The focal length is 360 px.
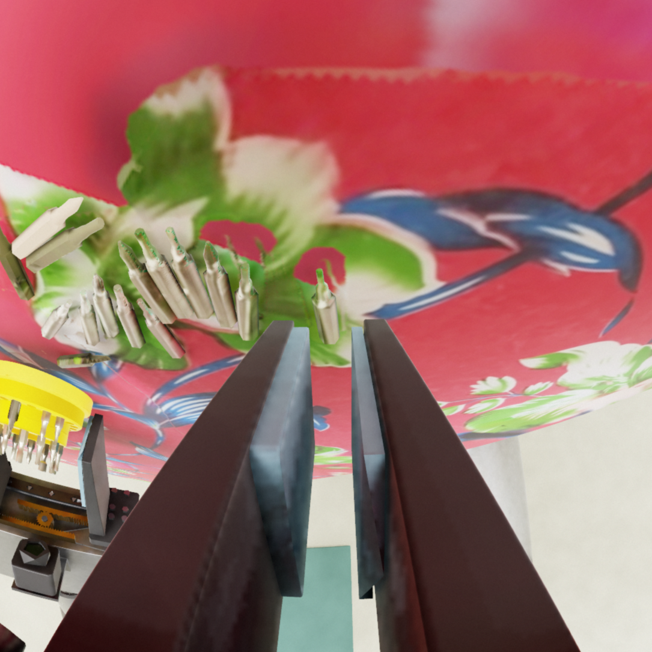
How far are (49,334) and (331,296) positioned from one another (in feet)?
0.256

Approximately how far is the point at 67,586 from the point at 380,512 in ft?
0.916

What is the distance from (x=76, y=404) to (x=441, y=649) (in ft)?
0.527

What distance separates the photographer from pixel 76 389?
127 millimetres

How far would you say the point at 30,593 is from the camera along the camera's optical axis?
105mm

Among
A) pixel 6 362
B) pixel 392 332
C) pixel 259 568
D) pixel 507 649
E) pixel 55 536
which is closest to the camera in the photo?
pixel 507 649

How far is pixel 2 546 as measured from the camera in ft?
0.423

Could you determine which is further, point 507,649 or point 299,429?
point 299,429

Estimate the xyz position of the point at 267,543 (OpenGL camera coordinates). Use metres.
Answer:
(-0.007, -0.026, -0.037)

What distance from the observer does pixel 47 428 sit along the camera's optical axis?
0.380ft

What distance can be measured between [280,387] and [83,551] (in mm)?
202

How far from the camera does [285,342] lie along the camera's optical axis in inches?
2.34

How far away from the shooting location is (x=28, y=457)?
0.125m

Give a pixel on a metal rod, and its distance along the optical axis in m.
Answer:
(24, 282), 0.062 m

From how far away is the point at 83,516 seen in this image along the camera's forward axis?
15.8cm

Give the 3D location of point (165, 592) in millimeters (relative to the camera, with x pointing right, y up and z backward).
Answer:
(-10, -16, -17)

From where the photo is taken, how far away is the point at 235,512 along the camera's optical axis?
2.7 centimetres

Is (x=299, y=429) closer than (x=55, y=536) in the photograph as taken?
Yes

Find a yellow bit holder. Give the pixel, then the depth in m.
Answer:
(64,411), 0.121 m
